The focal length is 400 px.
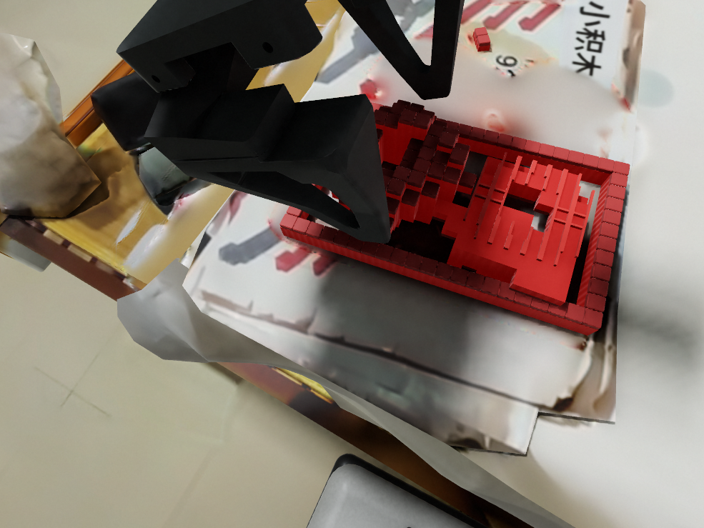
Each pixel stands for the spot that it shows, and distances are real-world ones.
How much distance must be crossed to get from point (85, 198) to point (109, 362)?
488 mm

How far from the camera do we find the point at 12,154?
0.552 meters

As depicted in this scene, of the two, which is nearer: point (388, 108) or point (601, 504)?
point (601, 504)

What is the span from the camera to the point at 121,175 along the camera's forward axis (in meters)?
0.629

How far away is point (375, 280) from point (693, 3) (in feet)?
0.926

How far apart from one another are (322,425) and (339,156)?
42.8 centimetres

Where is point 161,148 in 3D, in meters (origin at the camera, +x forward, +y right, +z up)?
(0.120, -0.057, 0.035)

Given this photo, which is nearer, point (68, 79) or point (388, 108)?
point (388, 108)

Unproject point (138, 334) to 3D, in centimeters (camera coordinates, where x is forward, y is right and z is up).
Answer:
(31.0, -16.6, -5.5)

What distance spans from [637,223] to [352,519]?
23.47 inches

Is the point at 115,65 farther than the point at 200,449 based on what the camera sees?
Yes

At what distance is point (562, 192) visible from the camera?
0.596 ft

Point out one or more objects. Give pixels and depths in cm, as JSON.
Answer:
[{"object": "crumpled bag", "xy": [16, 163], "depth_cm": 55.9}]

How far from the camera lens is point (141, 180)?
60.6 centimetres

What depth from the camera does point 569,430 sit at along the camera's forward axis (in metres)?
0.164

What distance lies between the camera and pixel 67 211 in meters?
0.597

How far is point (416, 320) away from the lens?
0.183 metres

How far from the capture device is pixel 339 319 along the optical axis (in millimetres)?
186
